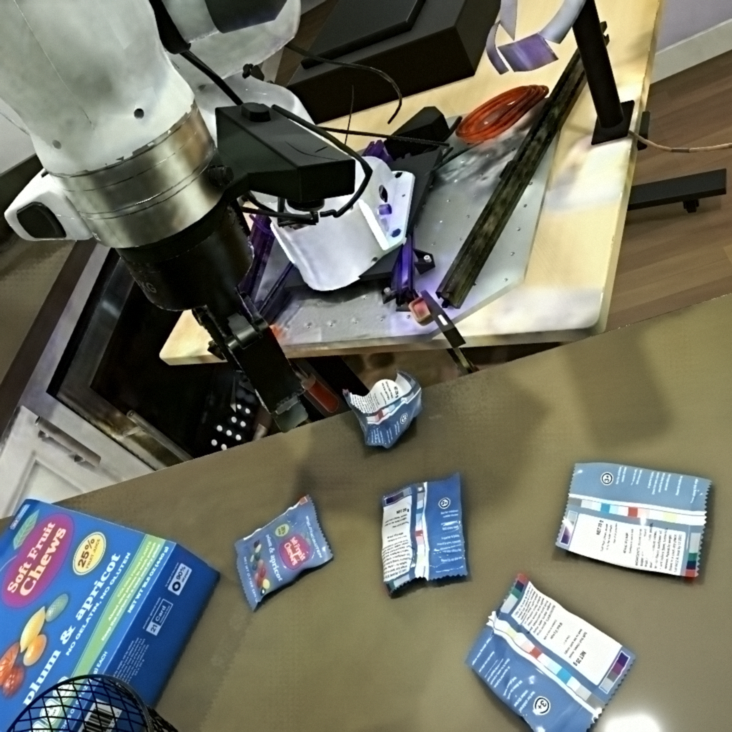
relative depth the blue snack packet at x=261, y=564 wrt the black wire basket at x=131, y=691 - 144 mm.
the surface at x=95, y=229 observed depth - 359 mm.
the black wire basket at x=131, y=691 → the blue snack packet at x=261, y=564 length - 158 mm.
